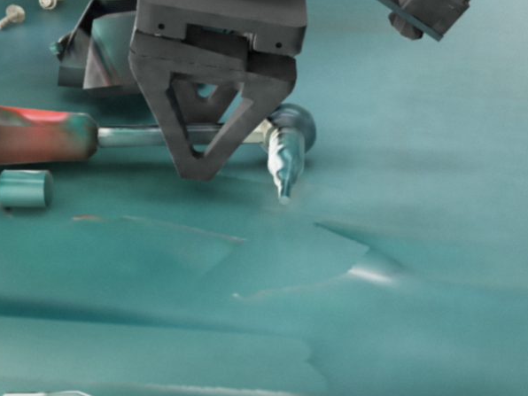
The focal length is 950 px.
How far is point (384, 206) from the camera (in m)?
0.43
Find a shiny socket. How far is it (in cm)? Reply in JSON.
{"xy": [9, 189], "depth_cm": 40.5}
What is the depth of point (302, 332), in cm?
33.7
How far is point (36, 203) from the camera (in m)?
0.41
